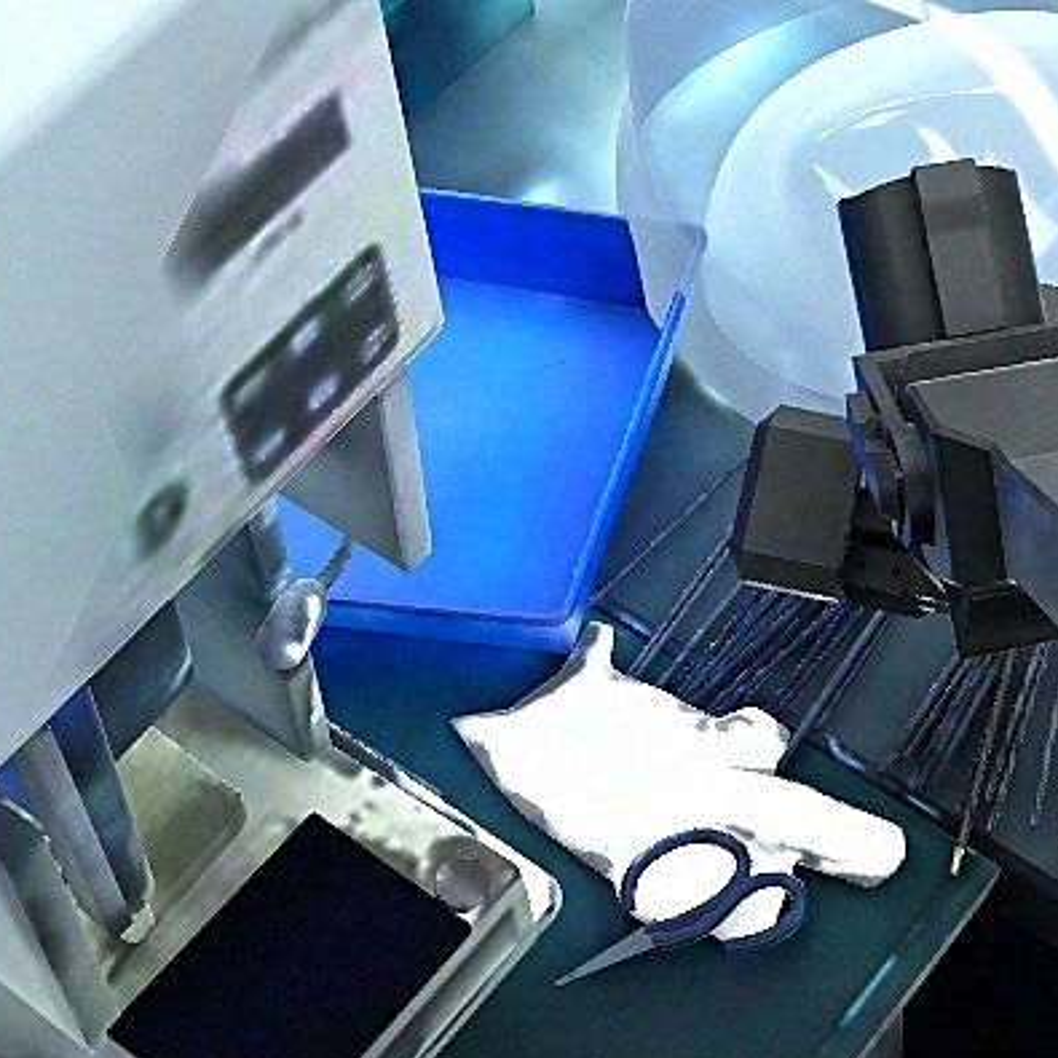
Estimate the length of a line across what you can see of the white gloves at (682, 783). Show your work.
True size ≈ 8.5 cm
Opposite edges: (605, 876), (748, 707)
Size in pixels = √((748 - 605)² + (876 - 707)²) = 221 px
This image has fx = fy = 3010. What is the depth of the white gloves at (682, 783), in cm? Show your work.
Distance from the camera = focal length × true size / size in pixels = 3010 × 8.5 / 221 = 115.8 cm
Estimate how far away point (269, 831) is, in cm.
103.6
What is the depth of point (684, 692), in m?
1.12
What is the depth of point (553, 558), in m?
1.16
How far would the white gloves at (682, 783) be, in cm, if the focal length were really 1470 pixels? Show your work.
Distance from the camera = focal length × true size / size in pixels = 1470 × 8.5 / 221 = 56.5 cm
